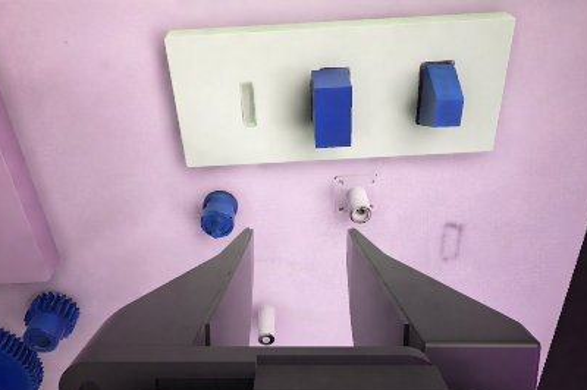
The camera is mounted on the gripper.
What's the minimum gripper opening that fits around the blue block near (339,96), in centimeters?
1.3 cm.
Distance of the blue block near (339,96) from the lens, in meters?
0.169 m.
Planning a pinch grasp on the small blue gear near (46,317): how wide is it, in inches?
0.9 in.
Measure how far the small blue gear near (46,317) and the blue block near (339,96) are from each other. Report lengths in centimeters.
16.5 cm.
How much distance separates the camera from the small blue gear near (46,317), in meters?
0.237 m.
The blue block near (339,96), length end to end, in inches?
1.1 in.
